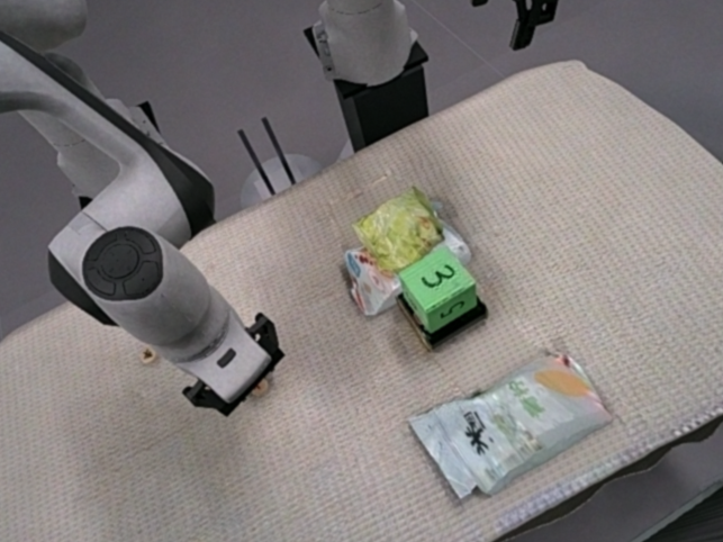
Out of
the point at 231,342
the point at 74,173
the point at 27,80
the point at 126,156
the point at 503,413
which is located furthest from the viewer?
the point at 74,173

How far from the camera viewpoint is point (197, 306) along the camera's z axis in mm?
545

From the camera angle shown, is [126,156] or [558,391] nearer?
[126,156]

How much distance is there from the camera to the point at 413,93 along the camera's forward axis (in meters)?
1.09

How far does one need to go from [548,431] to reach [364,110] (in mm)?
654

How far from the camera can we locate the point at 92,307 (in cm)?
54.6

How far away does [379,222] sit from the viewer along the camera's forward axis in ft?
2.69

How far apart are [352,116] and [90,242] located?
717mm

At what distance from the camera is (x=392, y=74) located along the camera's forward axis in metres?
1.04

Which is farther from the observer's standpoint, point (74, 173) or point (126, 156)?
point (74, 173)

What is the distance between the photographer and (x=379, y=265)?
800 millimetres

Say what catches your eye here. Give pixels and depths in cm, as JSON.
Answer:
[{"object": "green cube", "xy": [434, 290], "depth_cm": 70.9}, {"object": "white snack bag", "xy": [541, 390], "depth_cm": 72.1}, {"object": "yellow green snack bag", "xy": [400, 240], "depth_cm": 81.0}, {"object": "black luncheon meat tin", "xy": [405, 307], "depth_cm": 78.1}]

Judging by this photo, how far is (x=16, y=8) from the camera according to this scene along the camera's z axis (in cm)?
70.3

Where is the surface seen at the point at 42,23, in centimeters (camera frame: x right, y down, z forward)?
(-39.6, -30.8, 72.7)

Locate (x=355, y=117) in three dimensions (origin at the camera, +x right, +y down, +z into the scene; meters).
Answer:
(-0.010, -0.291, 1.111)

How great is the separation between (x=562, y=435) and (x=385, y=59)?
67.5 cm

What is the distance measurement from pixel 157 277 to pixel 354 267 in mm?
377

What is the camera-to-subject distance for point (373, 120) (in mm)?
1109
